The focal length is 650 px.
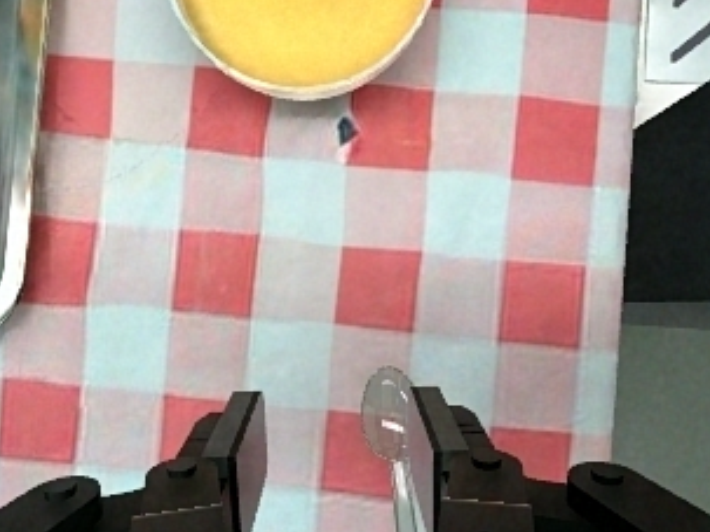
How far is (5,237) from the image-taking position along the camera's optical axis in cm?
30.5

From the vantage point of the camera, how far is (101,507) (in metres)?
0.103

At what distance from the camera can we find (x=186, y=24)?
27.1 centimetres

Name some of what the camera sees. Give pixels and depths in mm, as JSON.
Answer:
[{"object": "grey spoon", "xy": [378, 423], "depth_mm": 313}]

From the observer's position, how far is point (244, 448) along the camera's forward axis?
12.5 cm

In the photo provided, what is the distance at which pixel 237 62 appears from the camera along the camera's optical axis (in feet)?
0.929

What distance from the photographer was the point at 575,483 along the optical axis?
0.102 metres

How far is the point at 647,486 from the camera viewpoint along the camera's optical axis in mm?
101

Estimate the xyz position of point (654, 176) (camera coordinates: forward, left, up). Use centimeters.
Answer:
(46.5, -21.1, 6.1)

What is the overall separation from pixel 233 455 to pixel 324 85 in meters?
0.188

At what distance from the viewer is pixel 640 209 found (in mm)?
478

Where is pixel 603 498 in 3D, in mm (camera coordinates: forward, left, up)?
(98, -38, -36)
